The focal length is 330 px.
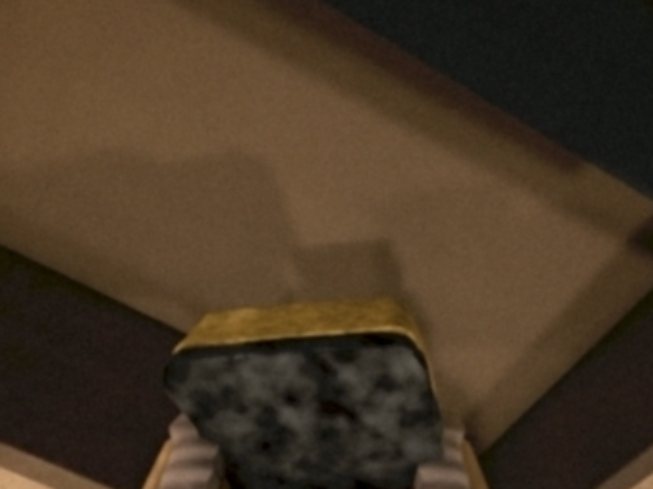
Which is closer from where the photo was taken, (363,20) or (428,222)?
(363,20)

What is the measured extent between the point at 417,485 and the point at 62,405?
0.192 meters

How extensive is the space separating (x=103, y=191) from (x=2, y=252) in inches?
3.86

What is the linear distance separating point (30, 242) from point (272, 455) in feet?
0.885

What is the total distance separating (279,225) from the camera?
22.6 centimetres

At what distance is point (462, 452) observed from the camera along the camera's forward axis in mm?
88

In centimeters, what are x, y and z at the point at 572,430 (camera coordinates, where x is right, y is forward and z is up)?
(16.5, 20.8, -12.5)

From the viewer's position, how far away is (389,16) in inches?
7.22

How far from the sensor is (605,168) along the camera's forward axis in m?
0.193

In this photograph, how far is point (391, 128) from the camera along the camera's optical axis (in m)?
0.200

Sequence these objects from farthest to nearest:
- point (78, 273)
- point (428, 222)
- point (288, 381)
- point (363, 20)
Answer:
1. point (78, 273)
2. point (428, 222)
3. point (363, 20)
4. point (288, 381)

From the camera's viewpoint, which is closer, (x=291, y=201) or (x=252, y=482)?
(x=252, y=482)

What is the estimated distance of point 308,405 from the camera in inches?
3.22

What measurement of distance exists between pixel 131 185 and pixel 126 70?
6.9 cm

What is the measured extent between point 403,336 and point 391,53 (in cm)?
16.9

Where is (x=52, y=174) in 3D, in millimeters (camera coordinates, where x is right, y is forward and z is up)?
(-187, 233, 47)

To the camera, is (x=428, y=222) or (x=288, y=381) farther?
(x=428, y=222)

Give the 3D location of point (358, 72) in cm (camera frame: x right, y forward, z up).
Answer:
(1.8, 19.3, 9.7)

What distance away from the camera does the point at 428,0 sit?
7.07 inches

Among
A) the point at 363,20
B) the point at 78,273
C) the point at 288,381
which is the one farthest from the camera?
the point at 78,273

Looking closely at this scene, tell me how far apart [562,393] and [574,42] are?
0.226 m

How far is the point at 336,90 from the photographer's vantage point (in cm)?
19.7

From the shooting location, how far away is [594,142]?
189 mm
